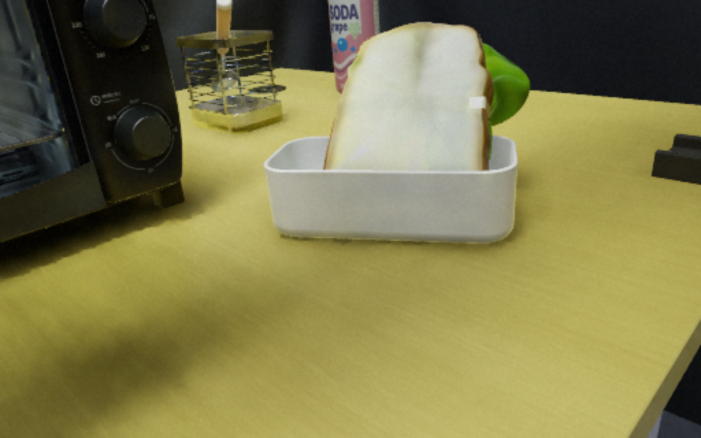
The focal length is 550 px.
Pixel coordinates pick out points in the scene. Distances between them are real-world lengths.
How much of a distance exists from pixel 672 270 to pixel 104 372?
11.32 inches

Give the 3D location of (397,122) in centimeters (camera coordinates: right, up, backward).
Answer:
(3.0, 6.1, -34.6)

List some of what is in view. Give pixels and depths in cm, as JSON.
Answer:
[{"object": "long-handled utensil", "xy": [225, 26], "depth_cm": 54.6}, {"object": "silver wire basket", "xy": [241, 107], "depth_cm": 69.0}, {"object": "white rectangular dish", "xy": [308, 212], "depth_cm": 34.2}]

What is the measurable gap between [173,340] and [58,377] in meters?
0.051

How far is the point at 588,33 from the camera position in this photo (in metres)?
1.070

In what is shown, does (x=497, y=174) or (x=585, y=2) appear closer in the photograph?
(x=497, y=174)

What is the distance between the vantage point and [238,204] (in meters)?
0.420

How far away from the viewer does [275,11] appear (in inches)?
38.21

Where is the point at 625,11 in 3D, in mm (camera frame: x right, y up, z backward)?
(499, 377, -995)

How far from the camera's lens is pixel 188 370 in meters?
0.245

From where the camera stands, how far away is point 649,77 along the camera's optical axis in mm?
1015

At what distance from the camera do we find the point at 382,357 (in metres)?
0.242

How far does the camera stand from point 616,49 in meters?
1.042

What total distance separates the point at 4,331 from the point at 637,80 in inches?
43.00

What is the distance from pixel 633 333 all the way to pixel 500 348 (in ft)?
0.198

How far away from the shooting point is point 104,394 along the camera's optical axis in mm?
234

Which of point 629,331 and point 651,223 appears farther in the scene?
point 651,223

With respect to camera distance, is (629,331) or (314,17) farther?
(314,17)
